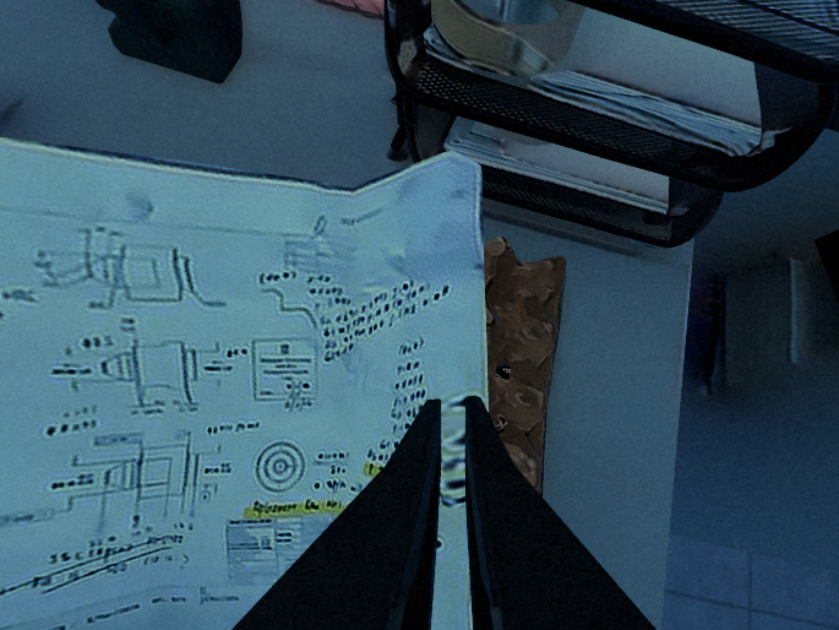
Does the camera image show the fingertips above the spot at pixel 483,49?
No.
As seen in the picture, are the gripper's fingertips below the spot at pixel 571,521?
No.
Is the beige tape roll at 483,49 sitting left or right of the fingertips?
Right.
